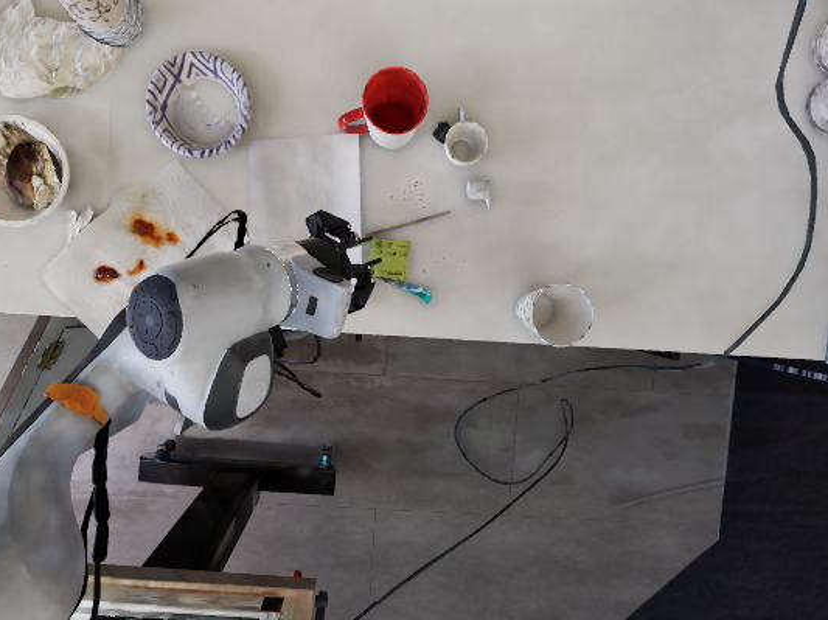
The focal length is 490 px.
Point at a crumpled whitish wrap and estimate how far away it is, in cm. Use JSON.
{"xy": [17, 67], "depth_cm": 70.3}
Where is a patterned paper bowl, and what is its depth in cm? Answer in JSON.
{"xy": [193, 95], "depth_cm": 75.7}
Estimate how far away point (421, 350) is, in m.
1.668
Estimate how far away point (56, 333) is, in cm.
85.4
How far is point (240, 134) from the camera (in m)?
0.727
